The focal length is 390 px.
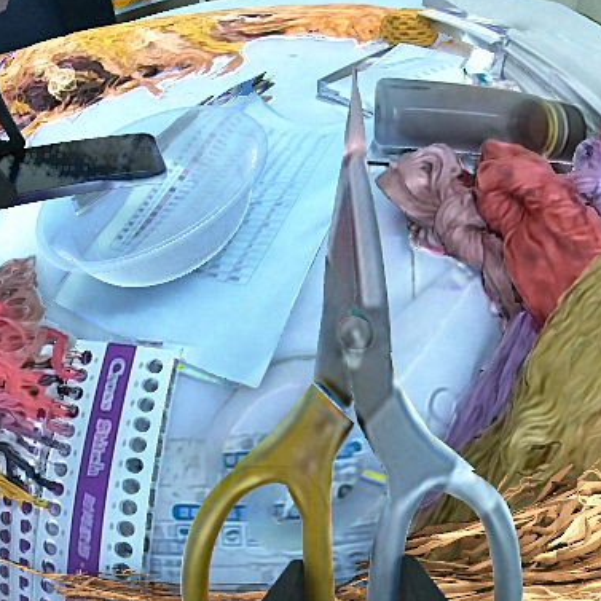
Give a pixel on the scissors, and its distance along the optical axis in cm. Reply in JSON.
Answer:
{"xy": [357, 365], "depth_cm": 11.7}

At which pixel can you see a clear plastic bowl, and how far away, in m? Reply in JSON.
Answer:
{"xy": [217, 172], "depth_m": 0.359}

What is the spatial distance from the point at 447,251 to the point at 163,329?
215 mm

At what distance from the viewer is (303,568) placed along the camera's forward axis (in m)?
0.093

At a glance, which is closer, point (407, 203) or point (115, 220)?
point (407, 203)

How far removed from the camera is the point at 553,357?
0.166 meters

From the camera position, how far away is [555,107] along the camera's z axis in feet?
0.945

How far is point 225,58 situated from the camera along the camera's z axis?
1.888 ft

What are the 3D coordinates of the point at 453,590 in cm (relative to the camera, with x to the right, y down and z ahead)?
(6.0, 12.3, 12.5)

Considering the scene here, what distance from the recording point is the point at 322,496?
100mm

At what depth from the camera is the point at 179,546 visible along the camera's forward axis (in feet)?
0.622

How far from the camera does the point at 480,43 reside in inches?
16.34

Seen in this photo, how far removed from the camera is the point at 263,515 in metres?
0.197

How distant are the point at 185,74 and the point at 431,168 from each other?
1.595 ft

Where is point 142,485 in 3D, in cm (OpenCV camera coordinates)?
(-9.7, 10.9, 20.6)

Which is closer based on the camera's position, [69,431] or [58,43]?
[69,431]

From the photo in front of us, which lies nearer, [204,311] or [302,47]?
[204,311]

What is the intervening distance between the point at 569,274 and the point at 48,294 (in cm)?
40.3

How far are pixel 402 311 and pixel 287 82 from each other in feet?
1.289

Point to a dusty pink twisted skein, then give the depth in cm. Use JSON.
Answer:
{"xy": [428, 192], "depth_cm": 27.1}
